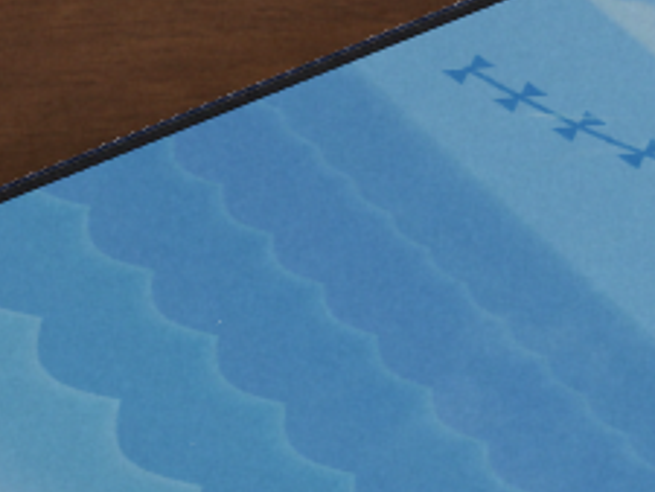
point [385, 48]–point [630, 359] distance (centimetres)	4.7
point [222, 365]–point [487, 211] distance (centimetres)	2.7
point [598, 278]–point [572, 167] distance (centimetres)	1.5
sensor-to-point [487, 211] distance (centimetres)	44.6
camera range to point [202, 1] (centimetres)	48.7
